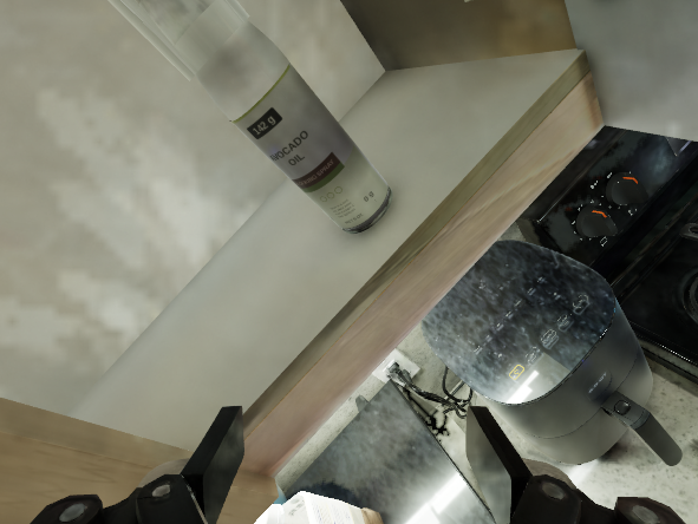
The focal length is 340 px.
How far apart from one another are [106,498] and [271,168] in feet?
1.190

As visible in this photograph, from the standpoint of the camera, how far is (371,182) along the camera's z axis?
0.833ft

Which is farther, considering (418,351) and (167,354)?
(418,351)

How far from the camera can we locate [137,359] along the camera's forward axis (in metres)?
0.425

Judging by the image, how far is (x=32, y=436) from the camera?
171 mm

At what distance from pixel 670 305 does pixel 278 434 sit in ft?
2.401

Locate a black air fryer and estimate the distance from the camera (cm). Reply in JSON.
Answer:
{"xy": [546, 301], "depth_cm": 51.8}

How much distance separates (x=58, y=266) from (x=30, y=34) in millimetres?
236

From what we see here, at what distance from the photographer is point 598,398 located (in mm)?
505

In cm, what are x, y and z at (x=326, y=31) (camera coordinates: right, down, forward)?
(-2.7, -28.1, 41.1)

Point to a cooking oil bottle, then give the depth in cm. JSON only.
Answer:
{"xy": [302, 146], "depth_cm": 22.1}

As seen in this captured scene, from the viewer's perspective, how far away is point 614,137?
54.7 centimetres

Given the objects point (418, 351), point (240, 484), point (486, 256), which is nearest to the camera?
point (240, 484)

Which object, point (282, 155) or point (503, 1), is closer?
point (282, 155)

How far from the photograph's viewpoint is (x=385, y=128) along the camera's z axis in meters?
0.357

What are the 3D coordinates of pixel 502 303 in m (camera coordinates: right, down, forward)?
(0.249, 0.068, 0.558)

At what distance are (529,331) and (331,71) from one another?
17.97 inches

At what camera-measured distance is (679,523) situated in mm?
80

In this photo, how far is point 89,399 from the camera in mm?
452
